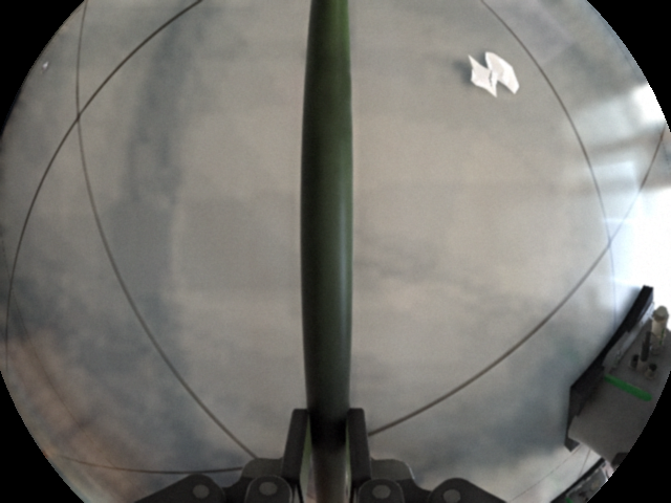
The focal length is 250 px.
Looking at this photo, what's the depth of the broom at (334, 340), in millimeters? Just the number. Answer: 75
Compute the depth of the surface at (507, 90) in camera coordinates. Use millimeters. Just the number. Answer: 125
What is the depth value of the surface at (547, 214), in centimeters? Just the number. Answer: 13.4
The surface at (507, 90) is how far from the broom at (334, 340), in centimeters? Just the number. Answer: 20.5
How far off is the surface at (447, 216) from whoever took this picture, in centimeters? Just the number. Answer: 13.6
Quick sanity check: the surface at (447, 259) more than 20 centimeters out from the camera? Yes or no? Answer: no
